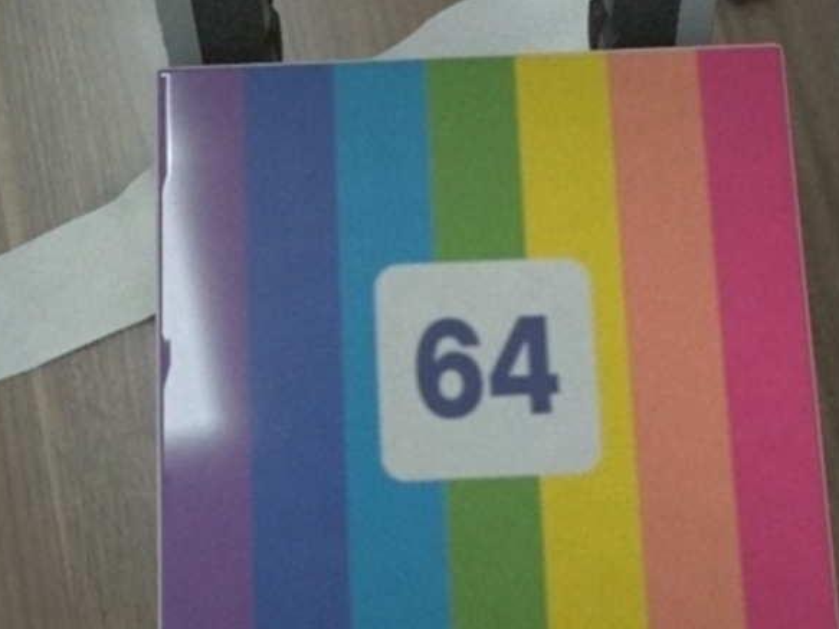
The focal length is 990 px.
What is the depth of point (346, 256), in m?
0.126
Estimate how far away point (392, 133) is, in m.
0.128
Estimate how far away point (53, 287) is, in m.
0.399
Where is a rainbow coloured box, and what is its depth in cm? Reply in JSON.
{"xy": [485, 439], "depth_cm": 12.3}
